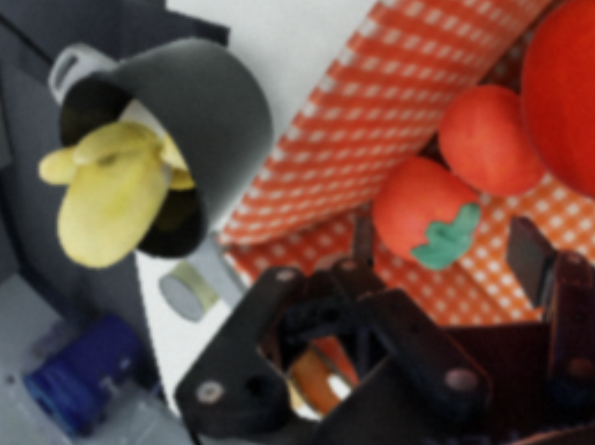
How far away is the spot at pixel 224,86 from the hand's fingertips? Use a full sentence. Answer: The spot at pixel 224,86 lies roughly 5.1 inches from the fingertips.
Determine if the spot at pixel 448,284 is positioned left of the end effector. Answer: No.
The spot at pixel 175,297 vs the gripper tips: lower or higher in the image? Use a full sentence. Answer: In the image, the spot at pixel 175,297 appears lower than the gripper tips.
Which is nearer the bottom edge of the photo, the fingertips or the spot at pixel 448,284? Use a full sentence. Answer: The spot at pixel 448,284 is nearer the bottom of the photo than the fingertips.
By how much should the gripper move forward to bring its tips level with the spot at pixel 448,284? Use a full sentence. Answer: The fingertips would draw level with the spot at pixel 448,284 after a forward move of 1.1 inches.
